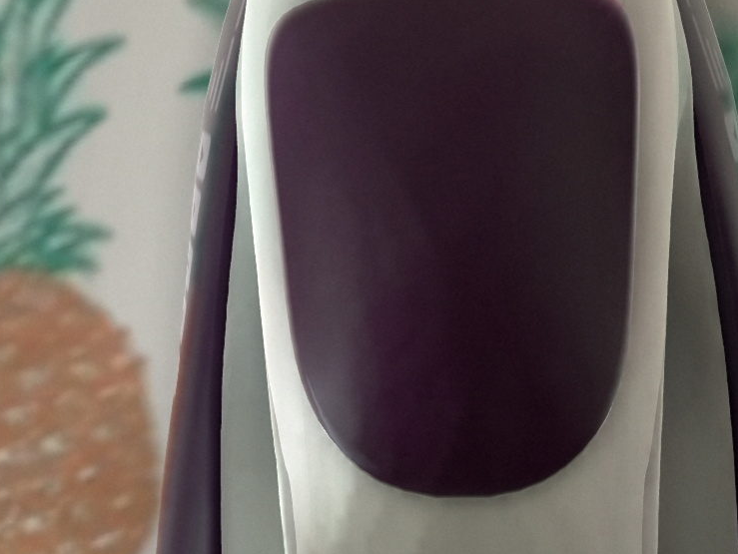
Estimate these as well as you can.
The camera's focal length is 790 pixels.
Q1. How far are the spot at pixel 720,390 and the spot at pixel 470,348 from each other? [cm] Number only.
A1. 8.2

Q2. How far are the spot at pixel 127,163 and the spot at pixel 686,386 from each other? [cm] Number only.
A2. 13.8

Q3. How far are the spot at pixel 511,156 and the spot at pixel 359,115 from each other? [cm] Number only.
A3. 1.1

Q4. What distance separates the spot at pixel 127,163 from the camera? [cm] Number only.
A4. 19.4

Q5. Depth estimate for the spot at pixel 470,348, please. [cm] Number only.
A5. 5.7

Q6. distance camera the spot at pixel 686,386
[cm] Number only.
A6. 11.8

Q7. please estimate depth for the spot at pixel 140,366
[cm] Number only.
A7. 21.2

